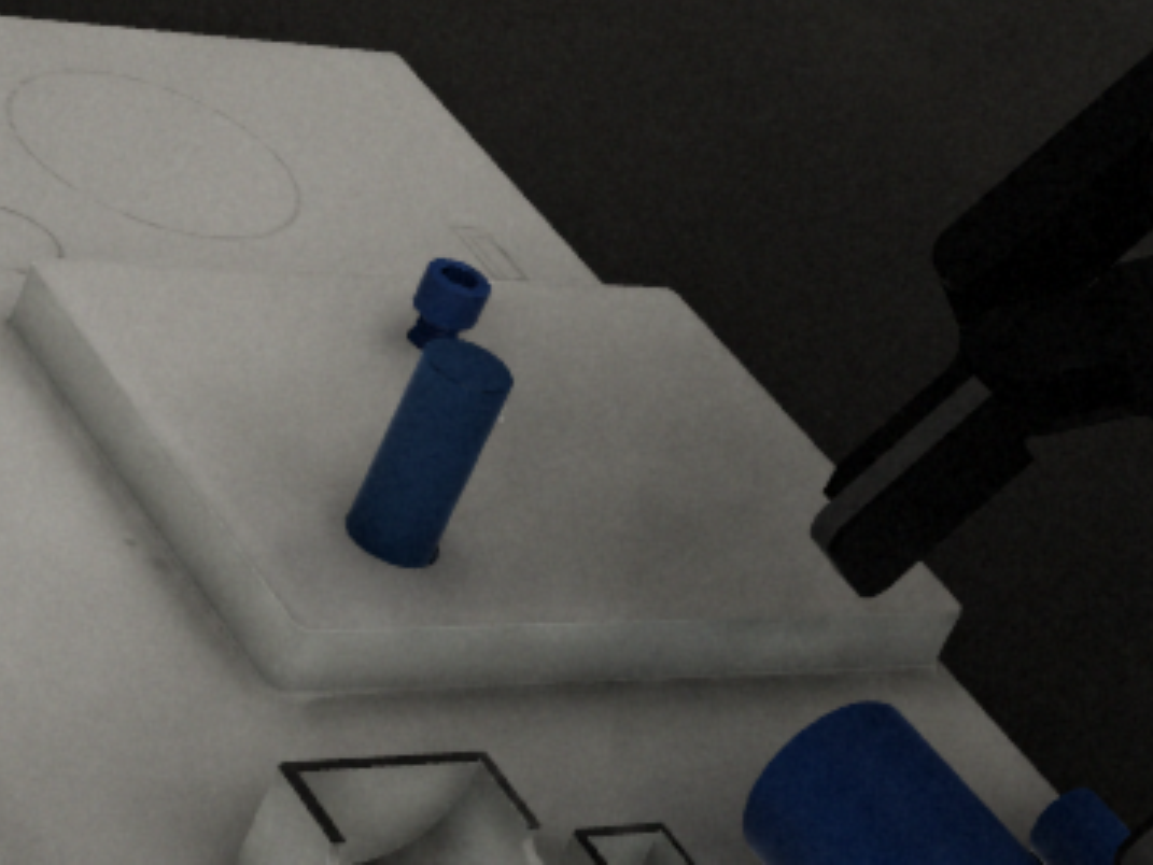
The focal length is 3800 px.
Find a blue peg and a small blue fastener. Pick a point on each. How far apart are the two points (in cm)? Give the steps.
Blue peg: at (447, 376), depth: about 62.1 cm
Small blue fastener: at (457, 292), depth: about 69.8 cm
Difference across the image: about 1.3 cm
Depth difference = 69.8 - 62.1 = 7.7 cm
Distance = sqrt(difference across the image^2 + depth difference^2) = sqrt(1.3^2 + 7.7^2) = 7.8 cm
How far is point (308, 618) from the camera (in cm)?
61.0
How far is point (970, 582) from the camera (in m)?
0.760
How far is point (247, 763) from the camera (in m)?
0.593
